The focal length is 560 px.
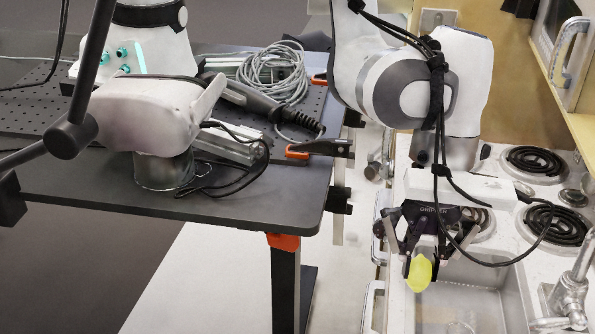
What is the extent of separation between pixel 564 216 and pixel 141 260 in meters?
1.19

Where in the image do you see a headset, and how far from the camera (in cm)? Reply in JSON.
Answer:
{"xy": [127, 115], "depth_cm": 76.0}

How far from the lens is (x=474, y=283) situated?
957mm

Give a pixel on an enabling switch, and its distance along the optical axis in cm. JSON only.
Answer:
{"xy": [242, 97], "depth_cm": 97.4}

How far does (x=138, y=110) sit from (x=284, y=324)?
69.6cm

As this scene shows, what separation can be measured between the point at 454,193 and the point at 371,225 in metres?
1.19

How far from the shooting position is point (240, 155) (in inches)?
33.61

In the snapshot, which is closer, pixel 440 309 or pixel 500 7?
pixel 440 309

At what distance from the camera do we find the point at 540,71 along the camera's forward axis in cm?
111.4

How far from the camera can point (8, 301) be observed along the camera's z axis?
1.54 m

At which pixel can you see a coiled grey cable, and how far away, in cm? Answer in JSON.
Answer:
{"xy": [297, 57], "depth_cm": 105.5}

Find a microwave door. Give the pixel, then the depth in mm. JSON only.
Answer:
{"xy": [566, 35], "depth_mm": 782}

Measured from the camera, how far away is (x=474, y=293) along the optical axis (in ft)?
3.10

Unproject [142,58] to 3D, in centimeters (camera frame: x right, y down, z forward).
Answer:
(-25.4, -17.7, 91.4)

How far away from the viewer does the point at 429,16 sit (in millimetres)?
1082

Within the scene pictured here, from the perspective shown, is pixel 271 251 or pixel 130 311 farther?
pixel 130 311

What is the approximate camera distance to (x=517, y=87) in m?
1.14

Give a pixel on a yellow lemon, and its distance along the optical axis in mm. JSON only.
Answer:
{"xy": [415, 277], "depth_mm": 798}

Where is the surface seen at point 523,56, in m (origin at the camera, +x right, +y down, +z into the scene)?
(0.445, -0.218, 1.104)

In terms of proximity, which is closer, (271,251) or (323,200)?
(323,200)

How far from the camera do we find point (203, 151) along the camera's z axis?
894mm

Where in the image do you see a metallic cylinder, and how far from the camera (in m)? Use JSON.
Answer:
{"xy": [150, 168], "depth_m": 0.807}

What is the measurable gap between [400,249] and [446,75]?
265mm
